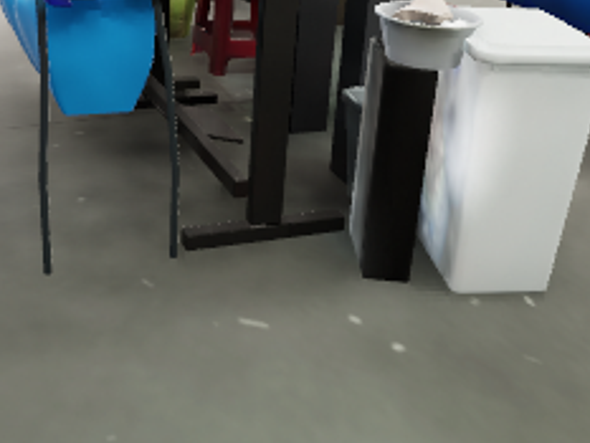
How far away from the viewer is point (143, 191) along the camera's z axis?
2.721m

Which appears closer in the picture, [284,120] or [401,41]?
[401,41]

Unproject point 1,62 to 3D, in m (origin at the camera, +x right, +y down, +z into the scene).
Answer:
(-1.195, -0.649, 3.721)

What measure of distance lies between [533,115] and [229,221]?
2.964 ft

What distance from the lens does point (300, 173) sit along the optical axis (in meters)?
2.928

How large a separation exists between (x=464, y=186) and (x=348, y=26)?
0.780m

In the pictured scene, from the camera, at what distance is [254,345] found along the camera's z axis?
80.75 inches

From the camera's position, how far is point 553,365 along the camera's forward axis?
6.803 ft

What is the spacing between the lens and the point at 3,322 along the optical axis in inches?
80.80

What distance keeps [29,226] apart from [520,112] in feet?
4.269

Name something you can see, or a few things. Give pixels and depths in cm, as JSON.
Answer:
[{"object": "black rectangular column", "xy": [381, 203], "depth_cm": 225.7}]

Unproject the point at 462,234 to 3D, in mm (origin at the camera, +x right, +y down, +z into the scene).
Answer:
(400, 29, 2235)

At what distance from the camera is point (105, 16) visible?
2102 mm

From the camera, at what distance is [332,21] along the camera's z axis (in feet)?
10.184

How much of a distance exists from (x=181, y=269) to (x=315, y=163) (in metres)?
0.832

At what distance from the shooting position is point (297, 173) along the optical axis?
2927 millimetres
